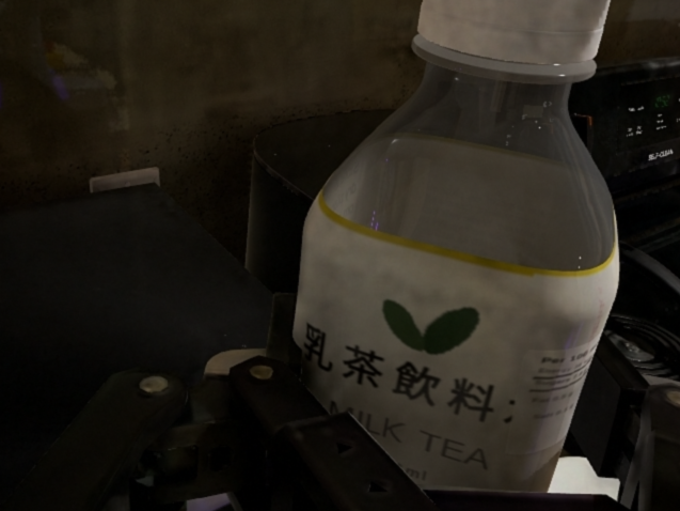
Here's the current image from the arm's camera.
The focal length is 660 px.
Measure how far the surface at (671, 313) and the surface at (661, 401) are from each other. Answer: 87.3 cm
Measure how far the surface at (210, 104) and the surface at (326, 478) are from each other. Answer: 59.9 cm
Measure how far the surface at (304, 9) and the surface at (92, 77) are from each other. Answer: 22.5 cm
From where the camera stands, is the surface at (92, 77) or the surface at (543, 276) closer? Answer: The surface at (543, 276)
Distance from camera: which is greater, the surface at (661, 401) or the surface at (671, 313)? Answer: The surface at (671, 313)
